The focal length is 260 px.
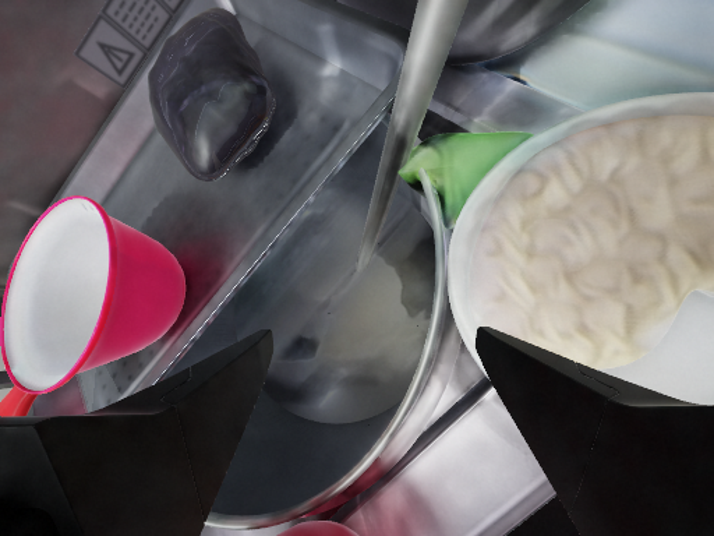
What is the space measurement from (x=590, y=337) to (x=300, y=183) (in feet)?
0.918

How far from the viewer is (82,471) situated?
1.55 inches

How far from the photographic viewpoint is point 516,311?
7.55 inches

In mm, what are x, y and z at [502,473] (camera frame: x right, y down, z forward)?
(120, 169, 213)

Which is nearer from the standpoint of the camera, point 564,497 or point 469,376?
point 564,497

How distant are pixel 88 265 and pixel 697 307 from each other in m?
0.592

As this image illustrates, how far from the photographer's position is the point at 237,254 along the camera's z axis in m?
0.297

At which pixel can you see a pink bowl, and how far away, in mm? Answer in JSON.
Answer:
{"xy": [71, 260], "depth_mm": 309}

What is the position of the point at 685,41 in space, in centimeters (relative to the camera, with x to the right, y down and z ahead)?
(21.3, -14.7, 16.8)

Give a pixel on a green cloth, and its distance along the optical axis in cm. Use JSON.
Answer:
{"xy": [473, 154], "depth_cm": 22.6}

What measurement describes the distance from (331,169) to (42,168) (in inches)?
19.52

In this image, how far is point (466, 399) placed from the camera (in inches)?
9.31

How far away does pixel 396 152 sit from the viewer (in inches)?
8.66

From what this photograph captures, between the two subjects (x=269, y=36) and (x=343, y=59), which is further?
(x=269, y=36)

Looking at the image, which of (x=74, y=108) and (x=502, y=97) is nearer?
(x=502, y=97)

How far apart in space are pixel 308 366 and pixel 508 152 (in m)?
0.480

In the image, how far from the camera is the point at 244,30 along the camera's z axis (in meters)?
0.374

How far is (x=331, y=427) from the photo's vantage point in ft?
1.518

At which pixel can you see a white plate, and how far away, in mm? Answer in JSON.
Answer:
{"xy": [704, 105], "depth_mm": 175}

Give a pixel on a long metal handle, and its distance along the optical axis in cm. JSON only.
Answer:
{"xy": [421, 59], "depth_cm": 15.2}

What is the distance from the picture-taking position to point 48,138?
379mm
